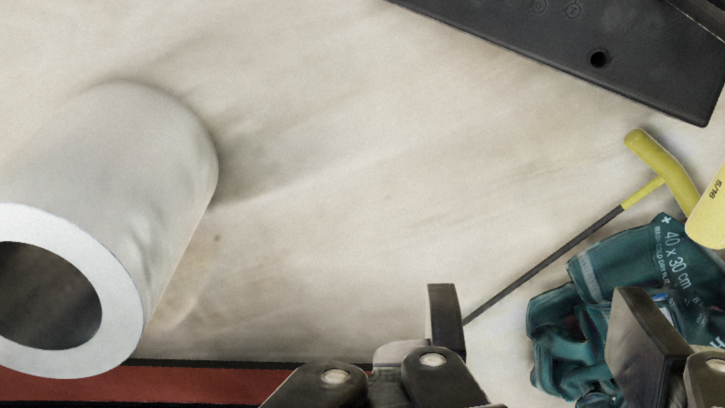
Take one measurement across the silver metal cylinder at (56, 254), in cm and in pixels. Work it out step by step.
True span ≈ 17.7 cm
Edges: (1, 365), (142, 83)
Span in pixels = sqrt((142 - 1)^2 + (365 - 83)^2) = 315 px
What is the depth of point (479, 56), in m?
0.386
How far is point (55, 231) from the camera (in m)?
0.281
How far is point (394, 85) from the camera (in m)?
0.396
